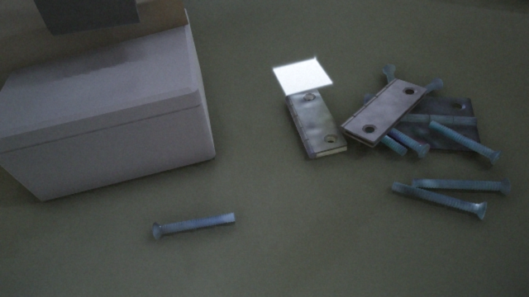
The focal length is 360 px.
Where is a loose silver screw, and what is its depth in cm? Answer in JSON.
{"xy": [222, 219], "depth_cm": 14.2}
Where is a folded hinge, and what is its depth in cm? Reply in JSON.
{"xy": [304, 116], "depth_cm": 17.9}
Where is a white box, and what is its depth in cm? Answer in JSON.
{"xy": [49, 115], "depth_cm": 13.9}
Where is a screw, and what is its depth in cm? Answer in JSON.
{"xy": [504, 187], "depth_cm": 13.6}
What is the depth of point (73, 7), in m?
0.135
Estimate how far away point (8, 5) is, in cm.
18.9
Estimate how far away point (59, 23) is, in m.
0.137
